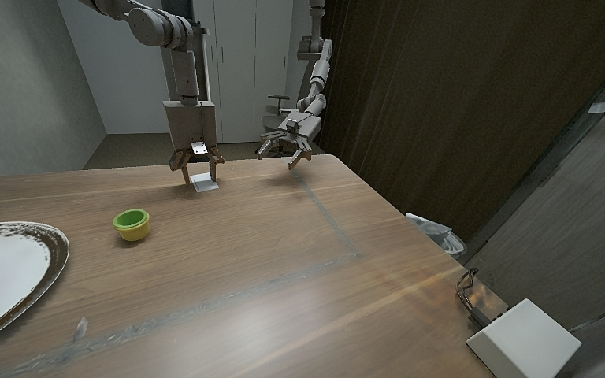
The estimated depth of the white card at (198, 183) from the camera is fifty-seven centimetres.
The estimated depth of the yellow cup at (133, 232) from the camera is thirty-eight centimetres.
The estimated depth of the spot at pixel (413, 61) from the camera is one hundred sixty-six centimetres.
Measured from the camera, the spot at pixel (131, 314) is thirty centimetres away.
The estimated depth of the spot at pixel (417, 85) from the camera is one hundred sixty-five centimetres.
The range offset of the spot at pixel (365, 151) beyond the spot at pixel (432, 192) is sixty-one centimetres.
From the lens, the spot at pixel (428, 17) is about one hundred fifty-two centimetres away.
The camera is separated from the spot at pixel (484, 224) by one hundred thirty-nine centimetres.
